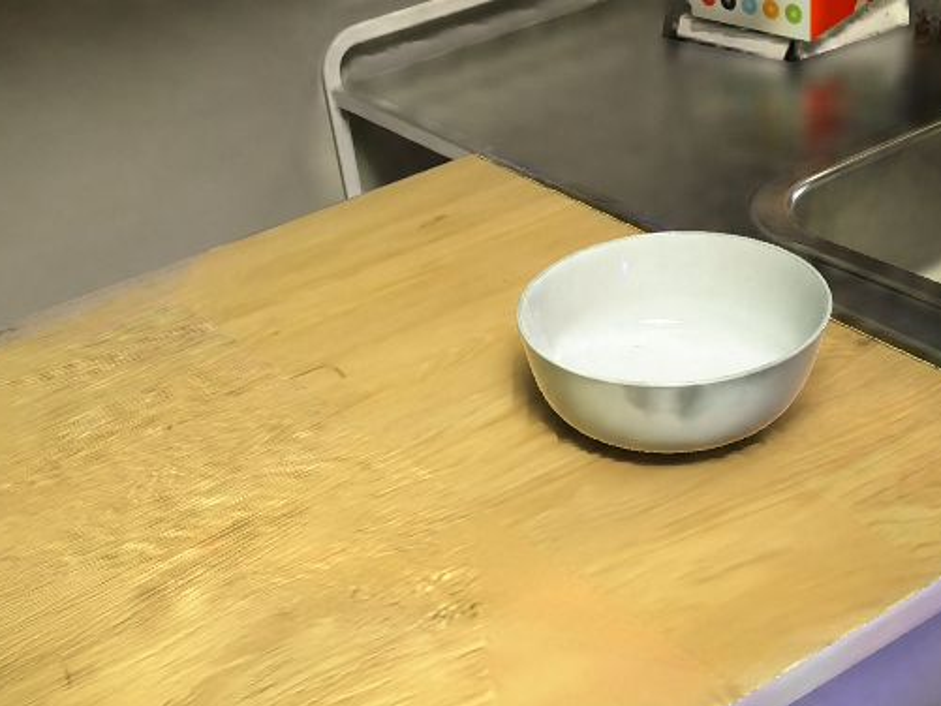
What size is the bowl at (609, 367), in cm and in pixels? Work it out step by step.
Actual size ≈ 15.8 cm
Opposite edges: (522, 341), (820, 341)
Size in pixels = 820 - 522 = 298 px
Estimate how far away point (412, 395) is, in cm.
68.9
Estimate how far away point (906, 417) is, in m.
0.581
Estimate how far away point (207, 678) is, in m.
0.511
